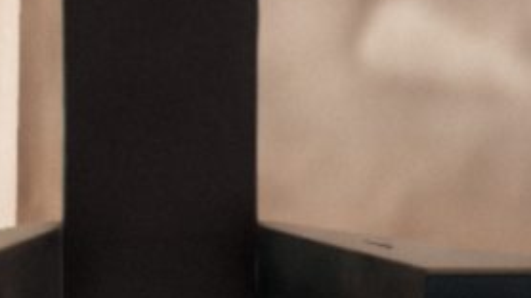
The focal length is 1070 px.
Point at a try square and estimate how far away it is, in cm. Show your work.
Location: (167, 65)
Edge pixels: (61, 64), (259, 62)
Size in pixels = √((259 - 61)² + (64 - 62)²) = 198 px
Physical size ≈ 3.0 cm
Distance from the camera = focal length × physical size / size in pixels = 1070 × 3.0 / 198 = 16.2 cm
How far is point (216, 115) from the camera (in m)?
0.161
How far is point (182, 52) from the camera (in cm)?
16.0
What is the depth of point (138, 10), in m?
0.159
